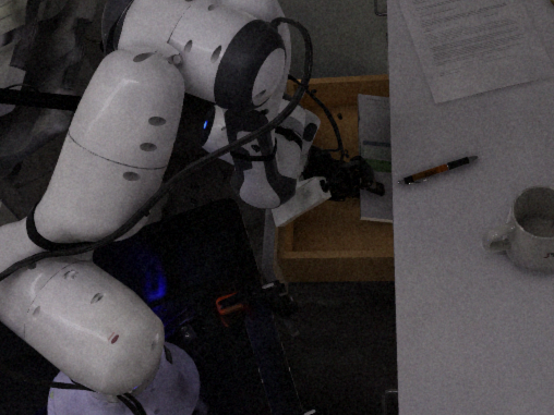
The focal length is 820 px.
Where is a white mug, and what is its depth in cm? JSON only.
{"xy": [527, 227], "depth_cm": 127.1}
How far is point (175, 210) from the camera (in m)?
2.415
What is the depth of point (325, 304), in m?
2.165
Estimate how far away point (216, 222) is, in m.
1.371
